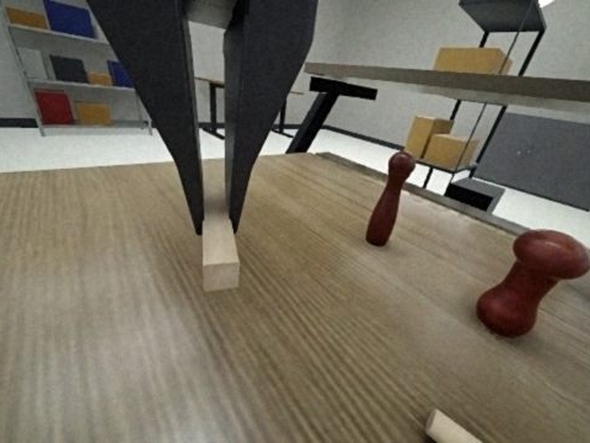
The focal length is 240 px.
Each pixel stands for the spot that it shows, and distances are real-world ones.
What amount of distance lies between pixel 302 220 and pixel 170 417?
0.508ft

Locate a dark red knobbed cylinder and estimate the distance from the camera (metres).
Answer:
[500,305], 0.125 metres

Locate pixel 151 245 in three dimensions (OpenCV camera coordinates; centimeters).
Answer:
(-9.1, 1.6, 15.9)

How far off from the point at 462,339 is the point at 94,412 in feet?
0.520

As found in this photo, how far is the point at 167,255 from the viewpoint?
0.153 metres

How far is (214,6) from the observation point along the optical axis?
4.06 inches

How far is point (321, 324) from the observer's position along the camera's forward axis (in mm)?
122

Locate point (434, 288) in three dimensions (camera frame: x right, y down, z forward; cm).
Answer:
(9.1, 4.4, 15.6)

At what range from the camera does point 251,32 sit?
69 millimetres

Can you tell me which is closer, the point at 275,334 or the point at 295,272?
the point at 275,334

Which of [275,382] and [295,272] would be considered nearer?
[275,382]

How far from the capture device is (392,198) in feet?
0.567

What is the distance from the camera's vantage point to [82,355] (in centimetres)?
9.7

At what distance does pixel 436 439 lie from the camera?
81mm

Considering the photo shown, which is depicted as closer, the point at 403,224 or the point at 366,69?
the point at 403,224

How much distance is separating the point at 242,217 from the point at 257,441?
0.492ft

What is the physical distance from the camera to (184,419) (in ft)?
0.271

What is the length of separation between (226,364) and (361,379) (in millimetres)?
56
